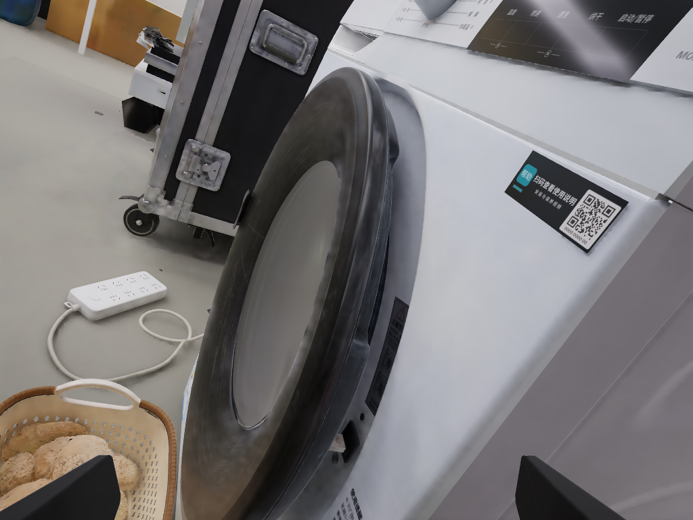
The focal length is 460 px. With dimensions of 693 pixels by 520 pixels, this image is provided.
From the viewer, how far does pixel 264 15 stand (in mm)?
1121

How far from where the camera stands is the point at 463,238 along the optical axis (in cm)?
26.0

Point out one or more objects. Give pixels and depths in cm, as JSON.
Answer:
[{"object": "power strip cable", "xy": [183, 342], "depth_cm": 105.2}, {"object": "white power strip", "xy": [118, 300], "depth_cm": 106.8}]

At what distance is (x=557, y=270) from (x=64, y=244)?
1.316m

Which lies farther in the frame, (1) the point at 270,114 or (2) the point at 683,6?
(1) the point at 270,114

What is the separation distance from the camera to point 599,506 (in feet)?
0.268

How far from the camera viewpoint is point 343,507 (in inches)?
11.50

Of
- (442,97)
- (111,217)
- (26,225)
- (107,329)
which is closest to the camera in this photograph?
(442,97)

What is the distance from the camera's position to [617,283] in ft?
0.621

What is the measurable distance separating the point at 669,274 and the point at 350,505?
0.219 m

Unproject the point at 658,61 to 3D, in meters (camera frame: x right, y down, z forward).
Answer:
(0.132, -0.083, 0.194)

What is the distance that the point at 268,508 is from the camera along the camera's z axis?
0.978 ft

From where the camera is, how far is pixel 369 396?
13.32 inches

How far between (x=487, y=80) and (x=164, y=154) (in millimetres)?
1100

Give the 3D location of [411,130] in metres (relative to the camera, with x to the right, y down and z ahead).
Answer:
(0.055, -0.111, 0.394)

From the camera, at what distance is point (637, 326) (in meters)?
0.204

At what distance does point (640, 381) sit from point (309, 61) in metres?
1.160

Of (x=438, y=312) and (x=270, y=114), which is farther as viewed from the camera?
(x=270, y=114)
